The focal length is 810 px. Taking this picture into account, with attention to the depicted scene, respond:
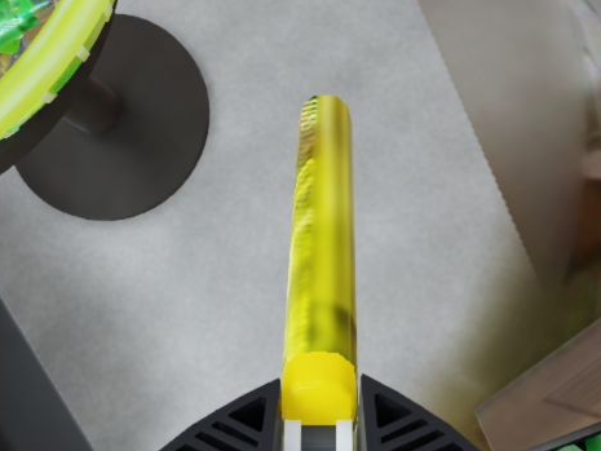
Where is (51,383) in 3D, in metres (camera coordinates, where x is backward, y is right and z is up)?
(-0.746, -0.229, -0.145)

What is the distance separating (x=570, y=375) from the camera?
0.566 metres

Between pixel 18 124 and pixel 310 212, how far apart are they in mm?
341

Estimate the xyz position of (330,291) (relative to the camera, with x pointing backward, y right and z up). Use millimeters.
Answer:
(-115, 4, -9)

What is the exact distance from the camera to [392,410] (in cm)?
10.0

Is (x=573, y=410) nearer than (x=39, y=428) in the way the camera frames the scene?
Yes

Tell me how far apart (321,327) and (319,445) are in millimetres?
16

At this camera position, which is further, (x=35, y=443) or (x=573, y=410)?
(x=35, y=443)

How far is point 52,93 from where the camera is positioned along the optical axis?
428mm

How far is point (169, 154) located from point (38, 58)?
1.600 feet

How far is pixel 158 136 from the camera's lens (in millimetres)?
838

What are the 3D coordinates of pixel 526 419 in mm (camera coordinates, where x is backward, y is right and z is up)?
(-523, 150, -129)

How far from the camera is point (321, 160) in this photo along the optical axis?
0.139 meters

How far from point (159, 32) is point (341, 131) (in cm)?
75.3

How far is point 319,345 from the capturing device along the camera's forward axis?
10.7 centimetres

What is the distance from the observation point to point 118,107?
83.3 centimetres

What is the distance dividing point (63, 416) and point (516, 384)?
408mm

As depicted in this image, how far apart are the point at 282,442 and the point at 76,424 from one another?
67.9 cm

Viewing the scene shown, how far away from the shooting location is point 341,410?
0.341 feet

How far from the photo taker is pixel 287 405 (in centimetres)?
10.4
